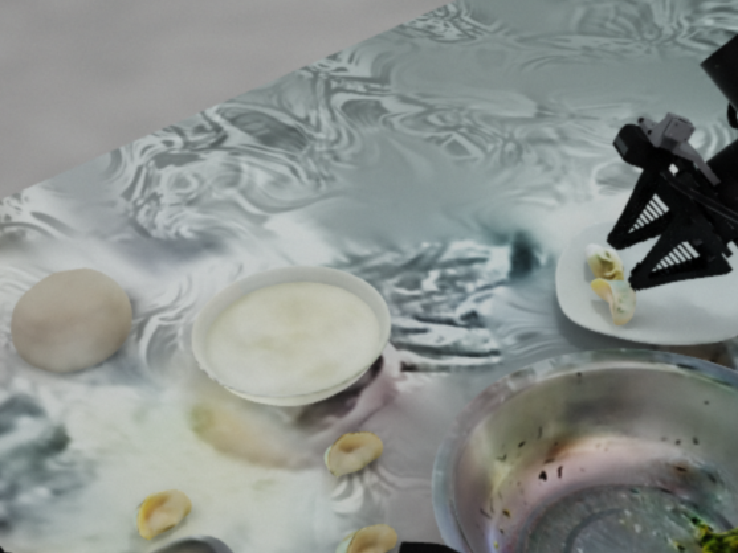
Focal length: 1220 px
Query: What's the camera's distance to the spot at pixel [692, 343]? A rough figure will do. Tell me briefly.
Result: Maybe 1.09 m.
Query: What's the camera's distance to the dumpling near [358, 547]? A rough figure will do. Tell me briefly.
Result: Maybe 0.94 m.
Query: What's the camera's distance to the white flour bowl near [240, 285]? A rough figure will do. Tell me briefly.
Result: Maybe 1.16 m.
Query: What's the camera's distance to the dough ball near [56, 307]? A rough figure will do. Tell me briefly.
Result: Maybe 1.15 m.
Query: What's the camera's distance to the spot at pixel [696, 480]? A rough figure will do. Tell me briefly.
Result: Maybe 0.98 m.
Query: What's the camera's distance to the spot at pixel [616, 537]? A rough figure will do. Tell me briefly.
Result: Maybe 0.95 m.
